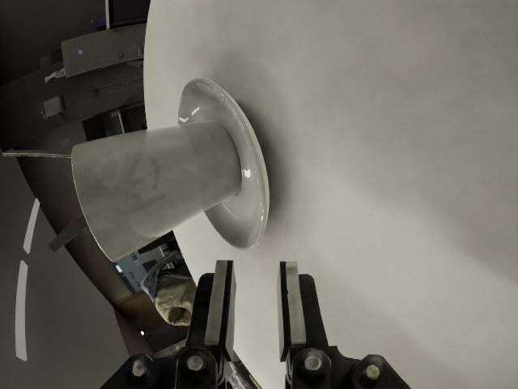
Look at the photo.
The along-axis distance from the fingertips to the white mug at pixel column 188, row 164 works out to 2.5 inches.
The along-axis distance from the fingertips to the spot at pixel column 169, row 217 works out to 1.8 inches.
The along-axis distance from the fingertips to the small white saucer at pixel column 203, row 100 works out to 5.0 inches.
The along-axis distance from the fingertips to the spot at pixel column 180, row 209 works out to 2.0 inches.
The along-axis distance from the fingertips to the spot at pixel column 100, row 156 works out to 1.7 inches.
The left-right offset of the white mug with respect to the end effector is 1.7 inches to the left.
In the photo, the small white saucer is found to the left of the gripper.
